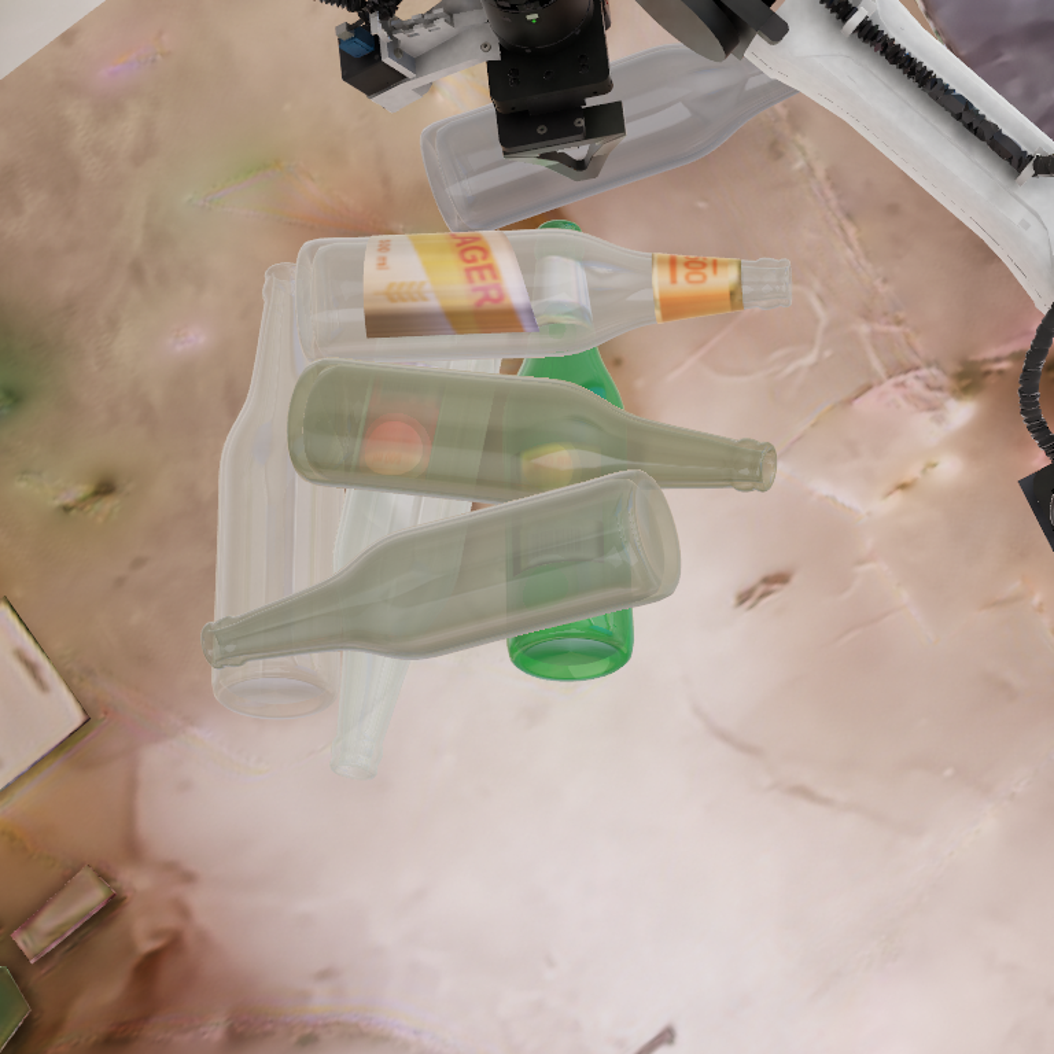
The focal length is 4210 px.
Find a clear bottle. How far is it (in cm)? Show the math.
Location: (400, 288)
Opposite edges: (295, 303), (791, 282)
Size in the image = √((791 - 295)² + (303 - 282)²) = 496 px
Physical size ≈ 27.6 cm
Distance from the camera = focal length · physical size / size in the image = 4210 · 27.6 / 496 = 234.3 cm
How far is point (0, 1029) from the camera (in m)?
2.367
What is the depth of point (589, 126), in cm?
226.6
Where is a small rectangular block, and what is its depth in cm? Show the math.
Location: (88, 888)
Opposite edges: (20, 948), (102, 879)
Size in the image = √((102 - 20)² + (948 - 879)²) = 107 px
Physical size ≈ 6.0 cm
Distance from the camera = focal length · physical size / size in the image = 4210 · 6.0 / 107 = 236.1 cm
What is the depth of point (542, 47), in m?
2.250
